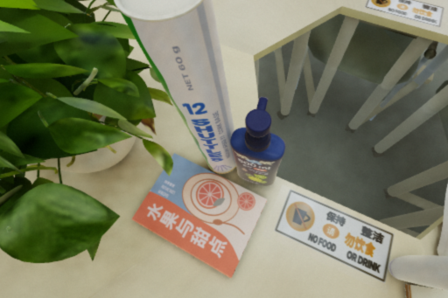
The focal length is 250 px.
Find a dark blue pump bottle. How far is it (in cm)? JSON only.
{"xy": [262, 162], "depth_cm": 36.2}
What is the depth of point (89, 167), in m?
0.454
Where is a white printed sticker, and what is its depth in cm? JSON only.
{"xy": [355, 233], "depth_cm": 46.0}
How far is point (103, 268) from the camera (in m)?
0.448
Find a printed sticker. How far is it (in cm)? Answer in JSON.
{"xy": [410, 5], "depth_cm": 70.1}
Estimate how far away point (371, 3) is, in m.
0.710
